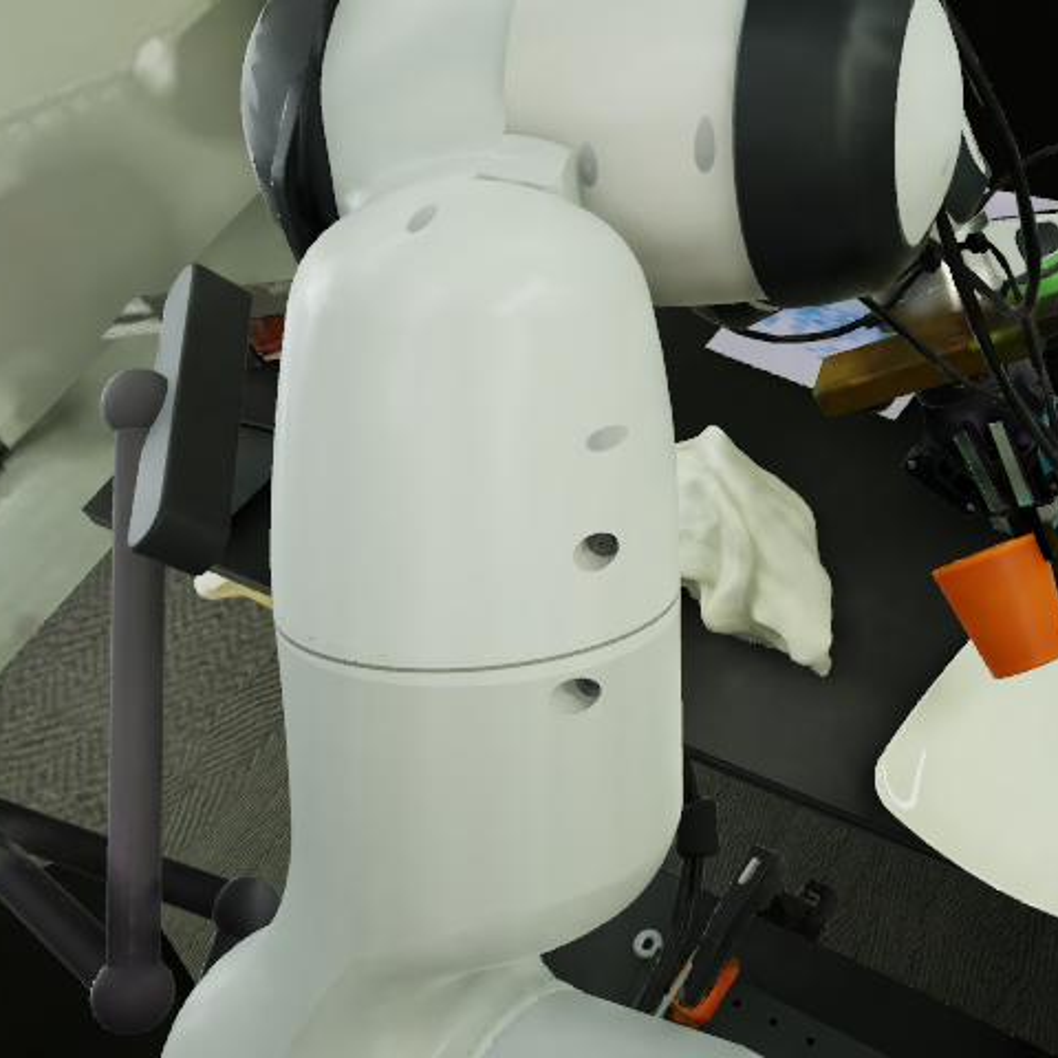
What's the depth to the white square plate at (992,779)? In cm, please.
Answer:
100.9 centimetres.
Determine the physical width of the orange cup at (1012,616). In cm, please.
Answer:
6.4 centimetres.
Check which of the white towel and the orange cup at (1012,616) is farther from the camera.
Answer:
The white towel.
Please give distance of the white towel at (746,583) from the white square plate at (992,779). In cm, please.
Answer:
24.2 centimetres.
